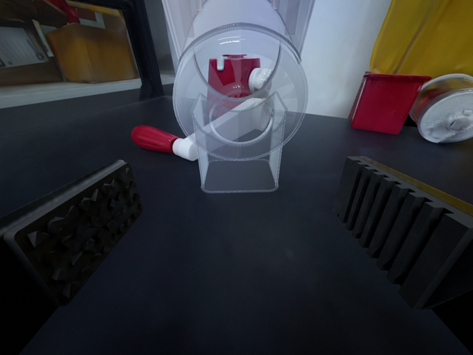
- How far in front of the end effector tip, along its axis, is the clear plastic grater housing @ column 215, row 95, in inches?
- 1.0 inches
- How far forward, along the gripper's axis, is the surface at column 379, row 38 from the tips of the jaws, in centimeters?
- 25.8 centimeters
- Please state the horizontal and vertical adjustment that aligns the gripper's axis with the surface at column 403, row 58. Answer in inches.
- right 9.3 inches, up 3.1 inches
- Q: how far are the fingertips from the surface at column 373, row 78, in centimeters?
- 28.1 centimeters
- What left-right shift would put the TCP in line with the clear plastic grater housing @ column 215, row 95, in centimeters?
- left 1.1 centimeters
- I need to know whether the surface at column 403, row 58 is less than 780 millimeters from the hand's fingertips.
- yes
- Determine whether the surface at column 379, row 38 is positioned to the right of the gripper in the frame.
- yes
